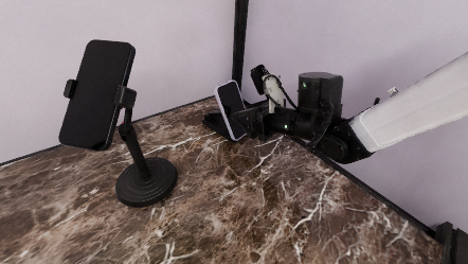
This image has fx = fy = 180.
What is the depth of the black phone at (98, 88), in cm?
23.6
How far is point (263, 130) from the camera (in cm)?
36.4
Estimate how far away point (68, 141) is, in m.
0.232
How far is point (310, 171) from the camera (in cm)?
46.6
